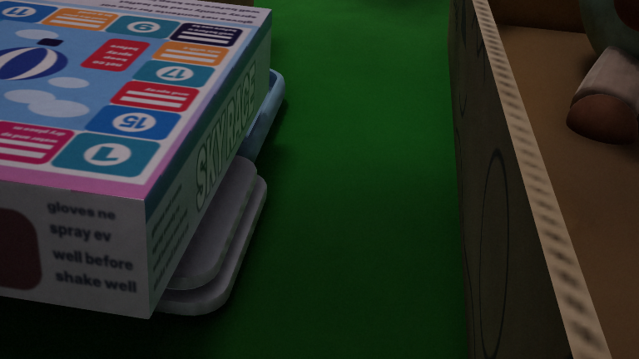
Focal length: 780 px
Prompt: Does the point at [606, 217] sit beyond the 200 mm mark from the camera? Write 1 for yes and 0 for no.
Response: 1

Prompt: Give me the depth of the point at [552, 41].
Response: 375 mm

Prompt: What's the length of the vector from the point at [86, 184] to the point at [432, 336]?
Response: 91 mm

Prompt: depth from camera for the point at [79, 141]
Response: 162 mm

